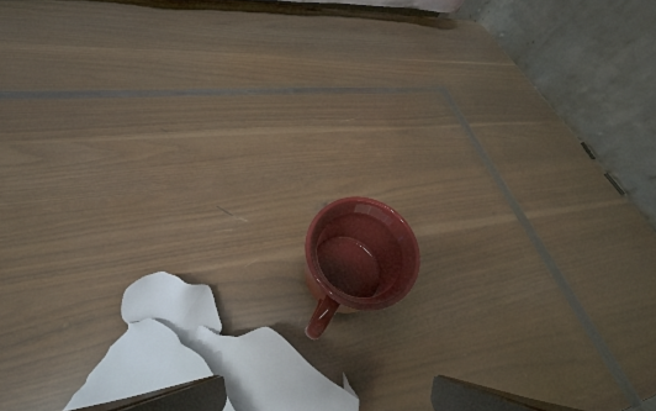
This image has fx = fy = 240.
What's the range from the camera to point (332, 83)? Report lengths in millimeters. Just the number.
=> 404
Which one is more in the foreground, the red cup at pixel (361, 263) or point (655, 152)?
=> red cup at pixel (361, 263)
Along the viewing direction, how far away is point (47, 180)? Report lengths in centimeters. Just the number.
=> 25.2
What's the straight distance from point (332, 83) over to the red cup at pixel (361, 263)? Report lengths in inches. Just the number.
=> 11.9
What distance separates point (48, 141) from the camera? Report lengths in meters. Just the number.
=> 0.275
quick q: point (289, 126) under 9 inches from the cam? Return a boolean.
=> false
